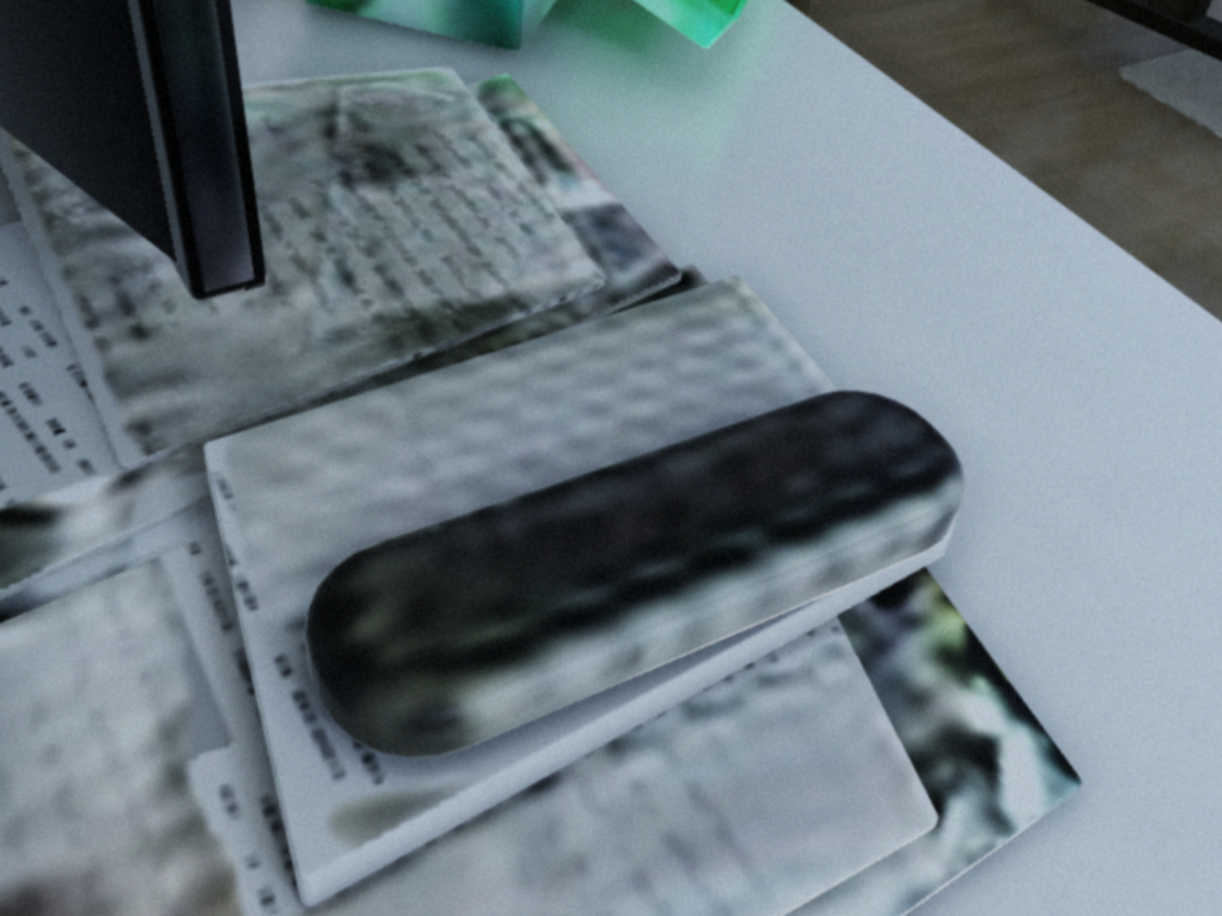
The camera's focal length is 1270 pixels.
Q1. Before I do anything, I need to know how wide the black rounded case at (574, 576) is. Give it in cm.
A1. around 4.0 cm

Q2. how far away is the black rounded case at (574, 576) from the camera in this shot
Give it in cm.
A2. around 22.2 cm

